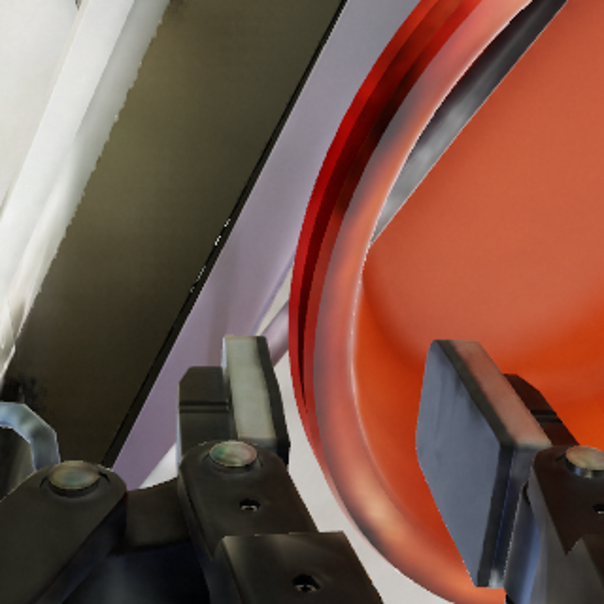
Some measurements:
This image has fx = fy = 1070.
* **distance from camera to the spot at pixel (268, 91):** 0.40 m
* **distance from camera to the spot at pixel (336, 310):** 0.18 m
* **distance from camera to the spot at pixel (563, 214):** 0.25 m
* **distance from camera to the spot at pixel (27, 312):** 0.61 m
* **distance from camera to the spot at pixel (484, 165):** 0.23 m
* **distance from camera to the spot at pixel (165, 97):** 0.51 m
